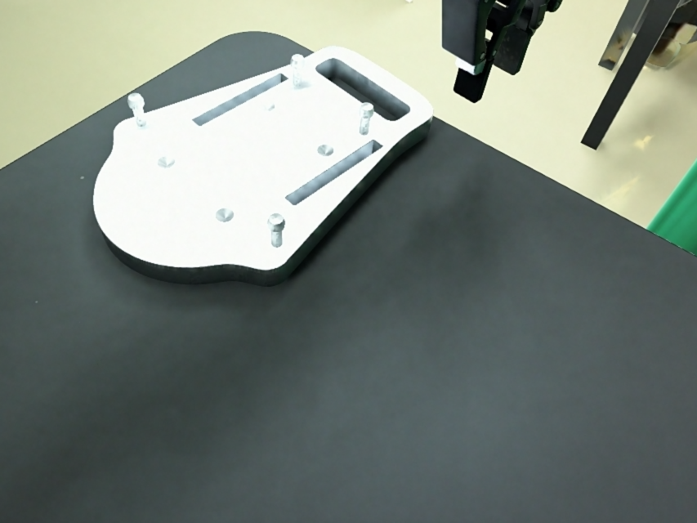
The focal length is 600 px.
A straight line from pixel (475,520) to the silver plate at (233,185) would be 27.3 centimetres long.
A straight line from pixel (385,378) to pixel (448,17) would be 22.9 centimetres long.
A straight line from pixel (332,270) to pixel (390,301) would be 4.7 centimetres long.
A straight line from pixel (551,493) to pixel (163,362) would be 24.4 centimetres long.
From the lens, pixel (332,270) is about 42.3 centimetres away.
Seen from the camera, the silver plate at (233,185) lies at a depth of 43.6 centimetres.
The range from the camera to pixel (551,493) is 34.2 centimetres.
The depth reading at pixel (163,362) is 37.2 centimetres.
